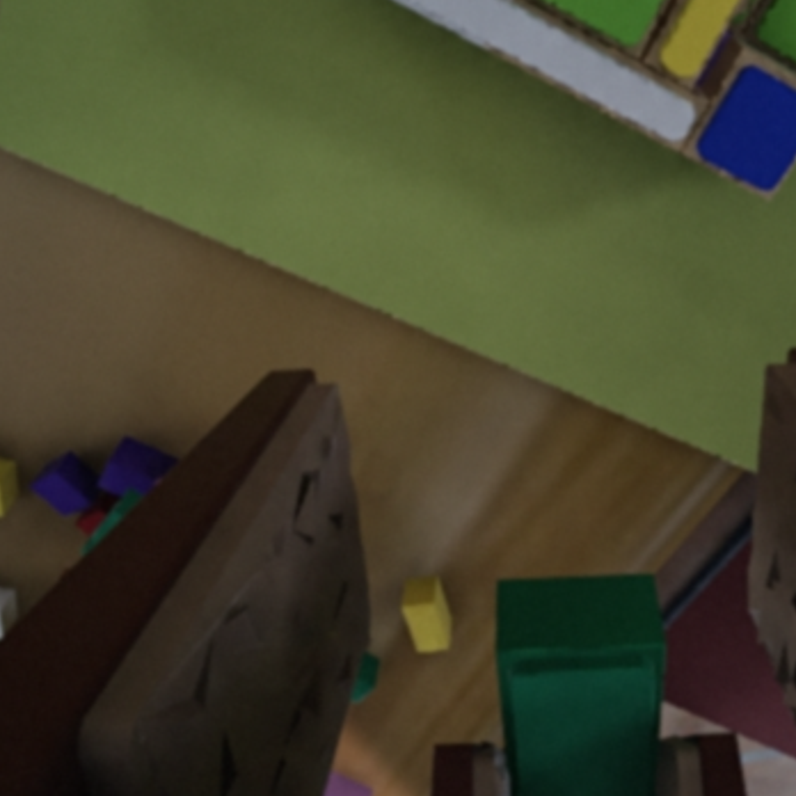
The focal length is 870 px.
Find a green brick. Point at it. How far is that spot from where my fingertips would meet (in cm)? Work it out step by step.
Where the fingertips would meet: pixel (555, 499), depth ≈ 7.1 cm
Green brick: pixel (595, 776), depth ≈ 8.9 cm
Forward = object depth - fingertip depth = 8.9 - 7.1 = 1.8 cm
Right of the fingertips ≈ 0.5 cm
Down from the fingertips ≈ 2.9 cm
Total distance = √(forward² + right² + down²) = √(1.8² + 0.5² + 2.9²) = 3.4 cm
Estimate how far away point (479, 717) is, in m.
0.250
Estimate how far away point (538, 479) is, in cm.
20.0
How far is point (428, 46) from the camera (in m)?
0.143
